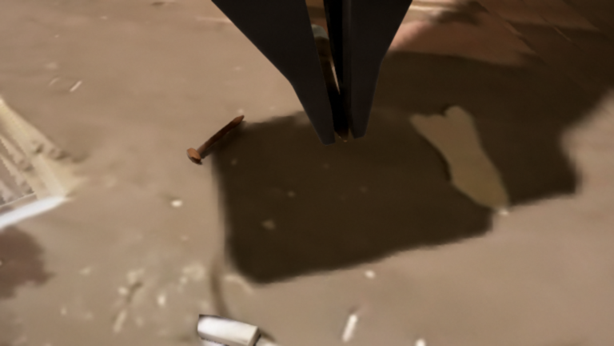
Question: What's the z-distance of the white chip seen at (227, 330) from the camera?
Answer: Maybe 316 mm.

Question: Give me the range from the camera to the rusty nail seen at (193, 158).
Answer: Somewhere near 379 mm.

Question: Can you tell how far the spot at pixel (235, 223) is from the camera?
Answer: It's about 355 mm away.

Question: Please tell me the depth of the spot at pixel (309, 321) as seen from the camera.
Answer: Estimated at 319 mm.

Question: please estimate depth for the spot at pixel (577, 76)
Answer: Around 382 mm.

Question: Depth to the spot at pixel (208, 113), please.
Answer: I'd say 400 mm.

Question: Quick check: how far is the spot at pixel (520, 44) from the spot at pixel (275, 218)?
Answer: Straight line: 112 mm.

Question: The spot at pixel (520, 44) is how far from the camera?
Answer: I'd say 400 mm.

